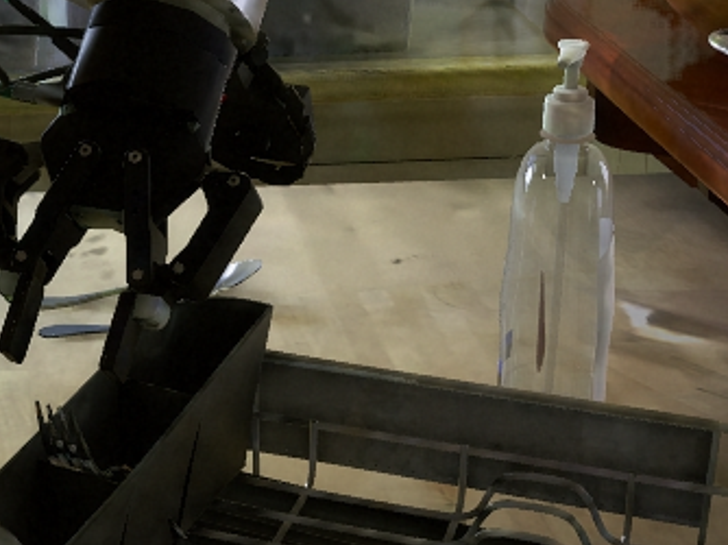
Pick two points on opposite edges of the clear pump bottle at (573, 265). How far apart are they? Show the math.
Real span ≈ 6.6 cm
Edge pixels: (505, 259), (614, 269)
Span in the image = √((614 − 505)² + (269 − 259)²) = 109 px
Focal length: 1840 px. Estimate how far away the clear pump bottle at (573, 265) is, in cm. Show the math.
Depth = focal length × real span / span in the image = 1840 × 6.6 / 109 = 111.4 cm
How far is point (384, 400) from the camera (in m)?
1.017
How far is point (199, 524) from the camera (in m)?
1.003
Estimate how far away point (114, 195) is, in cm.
85.0
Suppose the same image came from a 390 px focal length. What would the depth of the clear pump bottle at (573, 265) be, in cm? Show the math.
Depth = focal length × real span / span in the image = 390 × 6.6 / 109 = 23.6 cm
